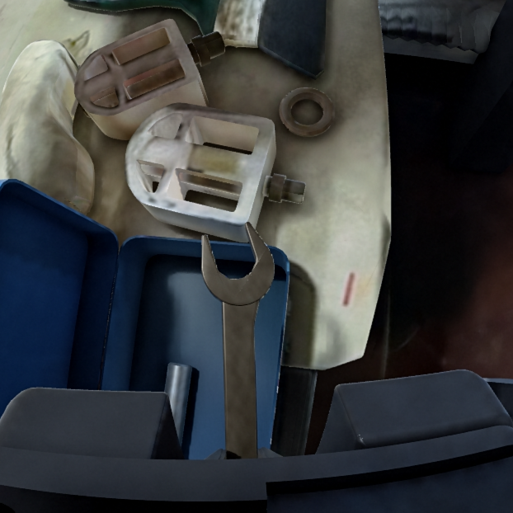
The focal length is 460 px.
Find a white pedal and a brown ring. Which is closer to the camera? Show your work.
White pedal: at (171, 165), depth ≈ 25.2 cm
Brown ring: at (330, 107), depth ≈ 27.7 cm
Comparison: 25.2 < 27.7
Answer: white pedal
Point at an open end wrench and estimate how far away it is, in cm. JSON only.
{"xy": [237, 360], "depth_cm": 15.6}
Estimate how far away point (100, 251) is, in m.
0.236
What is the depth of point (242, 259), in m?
0.257
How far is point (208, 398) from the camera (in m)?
0.244
